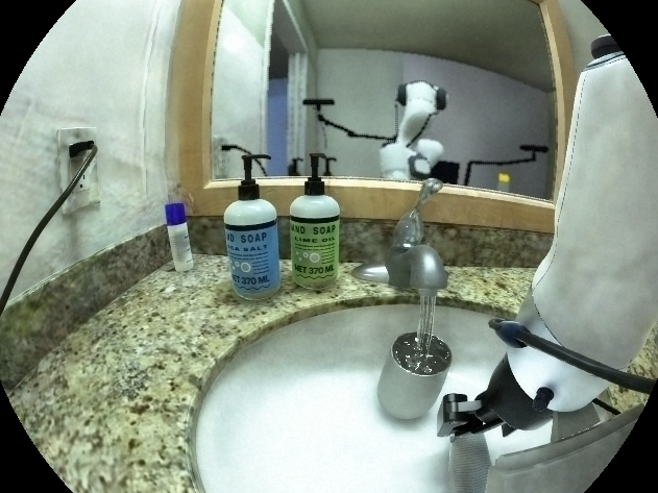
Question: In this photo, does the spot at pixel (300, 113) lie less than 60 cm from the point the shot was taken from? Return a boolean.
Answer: True

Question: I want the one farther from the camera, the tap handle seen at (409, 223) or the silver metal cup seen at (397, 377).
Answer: tap handle

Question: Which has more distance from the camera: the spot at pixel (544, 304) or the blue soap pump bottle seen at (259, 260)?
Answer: blue soap pump bottle seen at (259, 260)

